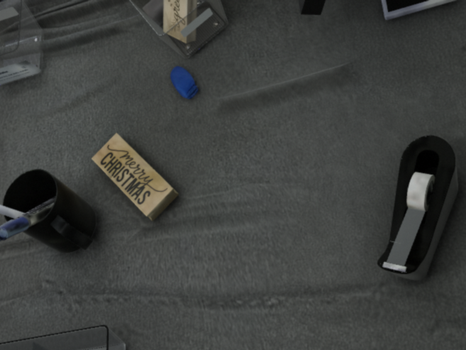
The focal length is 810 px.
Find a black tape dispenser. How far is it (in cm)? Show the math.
Location: (398, 257)
Edge pixels: (405, 278), (438, 136)
Apparent size = sqrt((438 - 405)^2 + (278 - 136)^2) = 146 px
Actual size ≈ 16.5 cm
Depth = focal length * actual size / apparent size = 810 * 16.5 / 146 = 91.5 cm
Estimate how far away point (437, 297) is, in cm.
89.4
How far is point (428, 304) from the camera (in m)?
0.894
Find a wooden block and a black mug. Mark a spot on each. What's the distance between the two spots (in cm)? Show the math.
Wooden block: pixel (138, 185), depth ≈ 107.3 cm
Black mug: pixel (79, 222), depth ≈ 105.9 cm
Gap across the image ≈ 9.0 cm
Depth gap = 107.3 - 105.9 = 1.4 cm
Total distance = sqrt(gap across the image^2 + depth gap^2) = sqrt(9.0^2 + 1.4^2) = 9.1 cm
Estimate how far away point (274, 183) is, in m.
1.024
